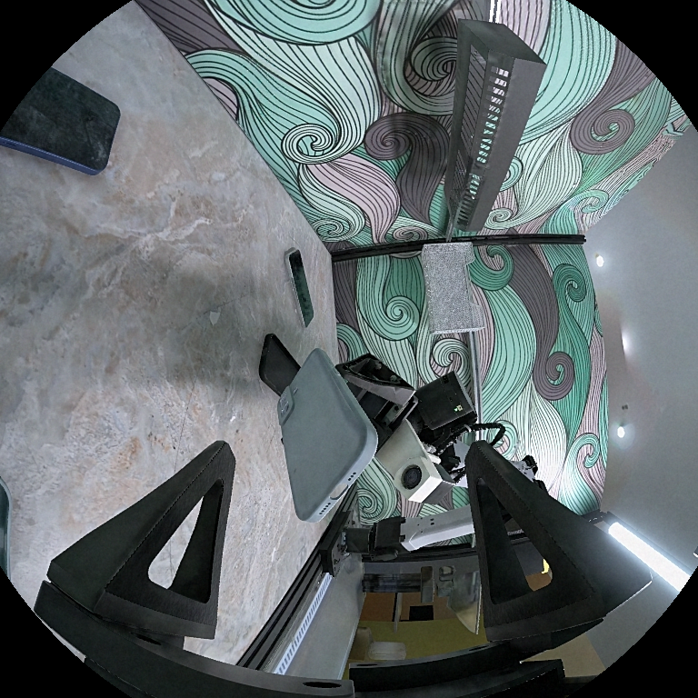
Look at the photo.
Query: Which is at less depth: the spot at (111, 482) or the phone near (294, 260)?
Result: spot at (111, 482)
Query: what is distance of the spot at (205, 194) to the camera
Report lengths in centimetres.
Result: 25.7
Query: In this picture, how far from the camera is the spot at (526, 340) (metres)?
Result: 0.780
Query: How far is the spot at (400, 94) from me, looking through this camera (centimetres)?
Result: 32.1
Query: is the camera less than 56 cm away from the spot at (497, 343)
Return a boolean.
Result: false
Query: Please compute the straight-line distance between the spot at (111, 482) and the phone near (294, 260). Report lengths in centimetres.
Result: 45.5
